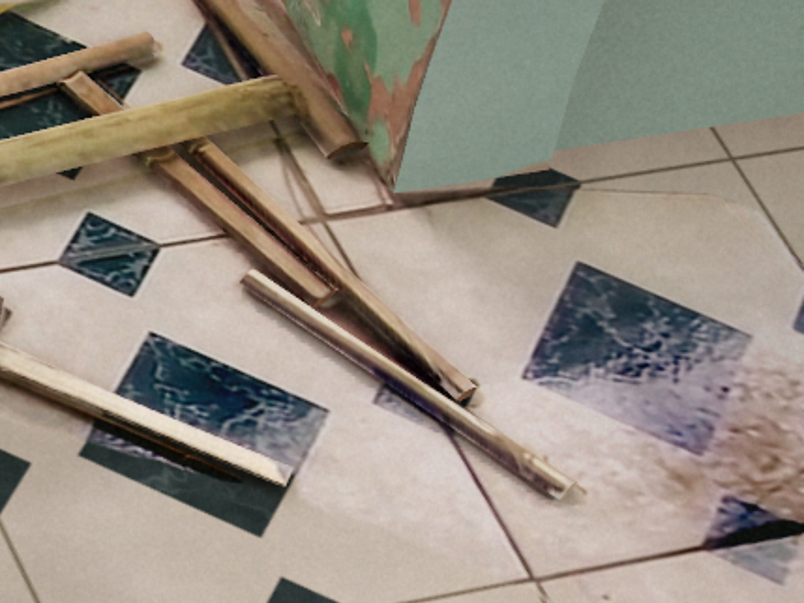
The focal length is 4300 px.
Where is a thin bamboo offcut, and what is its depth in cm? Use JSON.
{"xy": [544, 480], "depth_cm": 260.8}
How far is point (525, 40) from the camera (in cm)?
270.9
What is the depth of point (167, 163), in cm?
272.9
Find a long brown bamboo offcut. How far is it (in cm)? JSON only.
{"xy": [270, 253], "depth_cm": 269.4}
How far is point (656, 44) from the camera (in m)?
2.77
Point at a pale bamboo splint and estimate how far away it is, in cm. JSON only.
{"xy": [62, 382], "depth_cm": 258.3}
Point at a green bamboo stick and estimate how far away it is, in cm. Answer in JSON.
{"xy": [81, 133], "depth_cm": 270.9}
